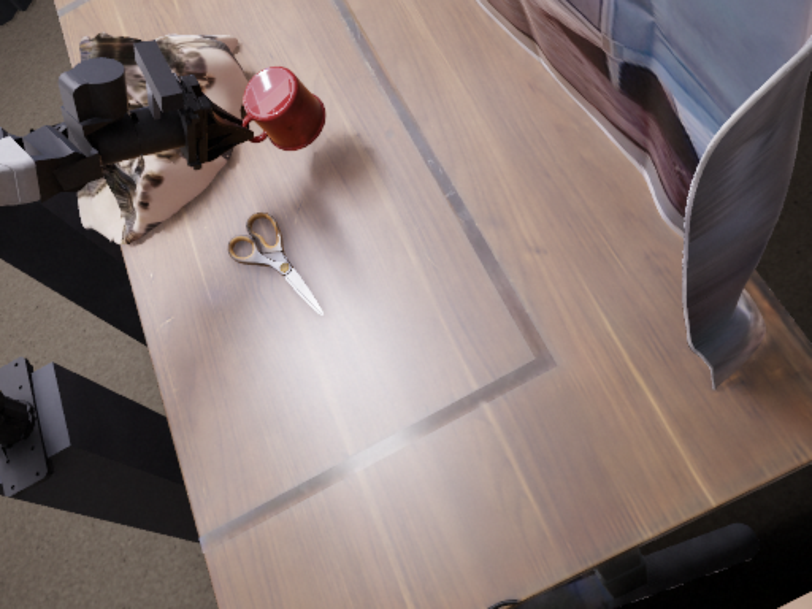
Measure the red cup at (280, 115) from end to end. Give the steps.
Real size ~ 11.0 cm
Edge pixels: (249, 84), (309, 144)
Size in pixels = sqrt((309 - 249)**2 + (144 - 84)**2) = 85 px
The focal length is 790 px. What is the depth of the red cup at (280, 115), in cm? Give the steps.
Distance from the camera = focal length * real size / size in pixels = 790 * 11.0 / 85 = 102.2 cm
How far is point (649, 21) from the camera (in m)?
0.757
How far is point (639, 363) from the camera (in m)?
0.918
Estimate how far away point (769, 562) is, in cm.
157.0
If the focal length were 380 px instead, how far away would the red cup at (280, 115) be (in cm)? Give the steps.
Distance from the camera = focal length * real size / size in pixels = 380 * 11.0 / 85 = 49.2 cm
